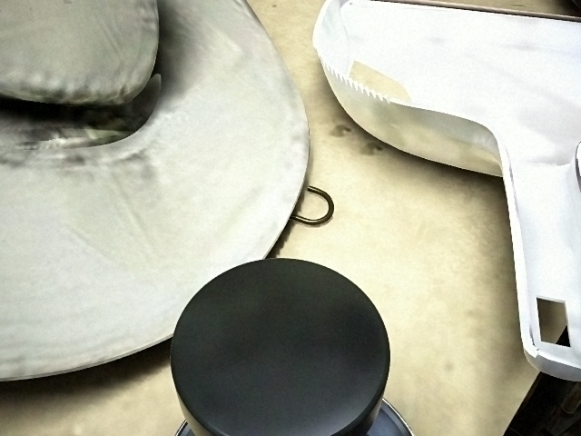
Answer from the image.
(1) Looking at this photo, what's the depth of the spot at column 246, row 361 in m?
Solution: 0.13
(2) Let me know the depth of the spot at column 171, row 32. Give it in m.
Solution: 0.34
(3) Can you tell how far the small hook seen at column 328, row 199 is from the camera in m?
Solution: 0.31
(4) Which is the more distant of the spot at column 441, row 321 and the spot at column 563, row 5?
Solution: spot at column 563, row 5
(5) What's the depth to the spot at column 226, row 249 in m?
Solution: 0.27
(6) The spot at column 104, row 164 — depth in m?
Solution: 0.27
